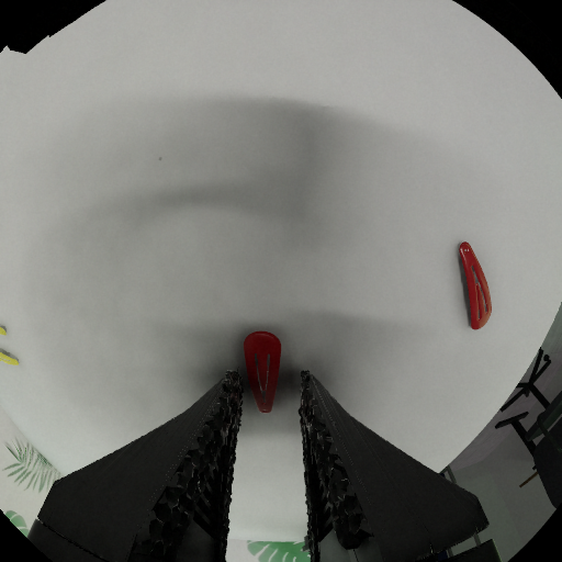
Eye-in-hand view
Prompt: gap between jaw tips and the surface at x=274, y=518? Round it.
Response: 0.24 m

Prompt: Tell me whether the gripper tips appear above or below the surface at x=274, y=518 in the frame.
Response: above

